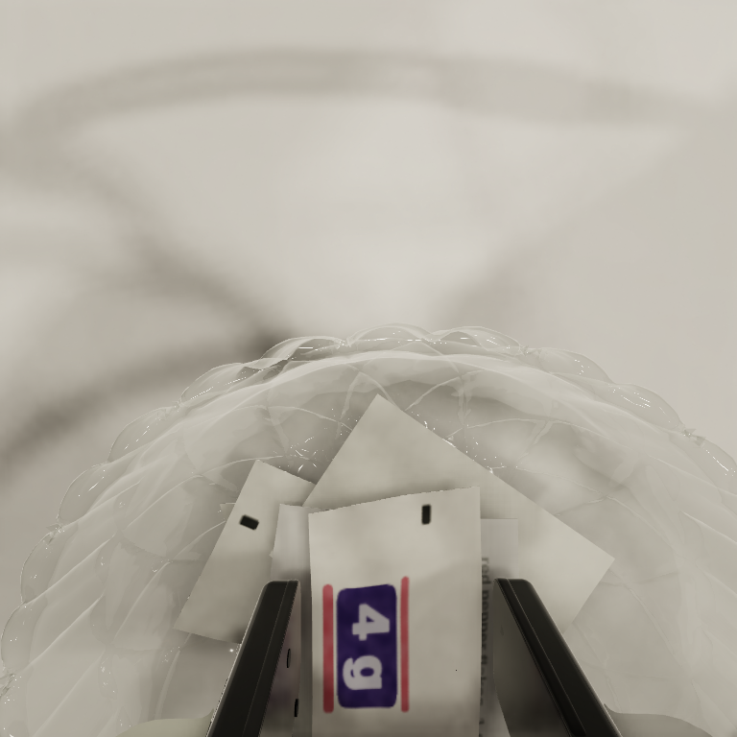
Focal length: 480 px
Check whether the distance from the camera to the small packet at (369, 554) exceeds 2 inches. Return a boolean.
True
3 inches — is point (426, 233) closer than that to the camera? Return a boolean.
False
Tell me how far into the scene point (42, 179) sits, measured from the camera. (in inches) Leave out the unit.
5
Could you estimate how far point (615, 352) is from the camera? (in inches) Leave out the unit.
5
Point (595, 173) and the small packet at (369, 554): distance? (in inches) Leave out the unit.
4
Along the viewing direction, how far away is point (595, 173)? (in inches) Leave out the unit.
5
distance camera point (406, 647)
(in inches) Leave out the unit.
4
Guess how far point (376, 563) is from the lens. (in inches) Leave out the unit.
4
